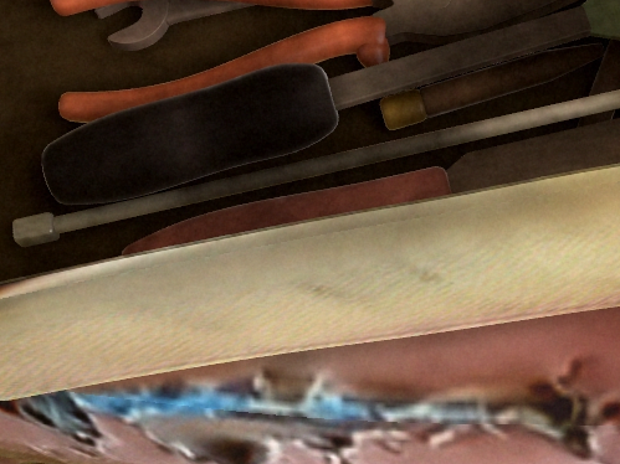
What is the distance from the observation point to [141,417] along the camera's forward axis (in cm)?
45.1

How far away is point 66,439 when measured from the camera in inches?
18.43

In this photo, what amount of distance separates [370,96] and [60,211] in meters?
0.104

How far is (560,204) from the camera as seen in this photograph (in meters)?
0.342

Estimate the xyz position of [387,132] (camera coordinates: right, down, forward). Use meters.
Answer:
(0.024, -0.031, 0.434)

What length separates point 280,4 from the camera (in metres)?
0.445

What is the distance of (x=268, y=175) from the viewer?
42.6 centimetres

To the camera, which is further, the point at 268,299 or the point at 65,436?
the point at 65,436

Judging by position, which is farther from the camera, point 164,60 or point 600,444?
point 164,60

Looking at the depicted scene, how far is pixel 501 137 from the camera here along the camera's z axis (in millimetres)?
428

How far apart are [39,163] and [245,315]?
113mm

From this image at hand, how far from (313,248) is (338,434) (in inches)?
4.23

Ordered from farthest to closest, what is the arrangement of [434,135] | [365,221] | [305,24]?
[305,24], [434,135], [365,221]

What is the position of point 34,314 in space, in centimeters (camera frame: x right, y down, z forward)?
(-6.9, 2.1, 35.5)

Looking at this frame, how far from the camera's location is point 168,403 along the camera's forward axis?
0.445m

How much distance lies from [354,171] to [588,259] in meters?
0.097

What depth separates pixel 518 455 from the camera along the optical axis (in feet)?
1.420
